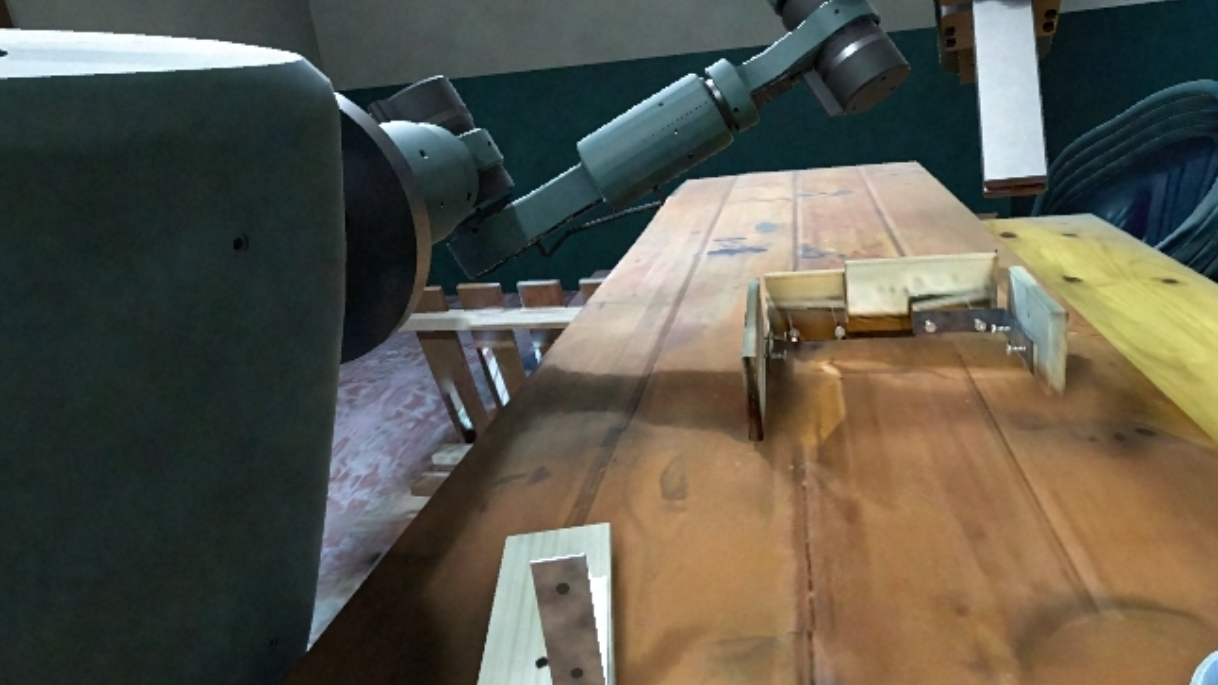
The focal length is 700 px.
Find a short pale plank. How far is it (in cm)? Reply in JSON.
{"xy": [560, 646], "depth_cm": 24.7}
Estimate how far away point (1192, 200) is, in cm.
171.2
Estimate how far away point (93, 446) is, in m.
0.20
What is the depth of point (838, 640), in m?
0.29
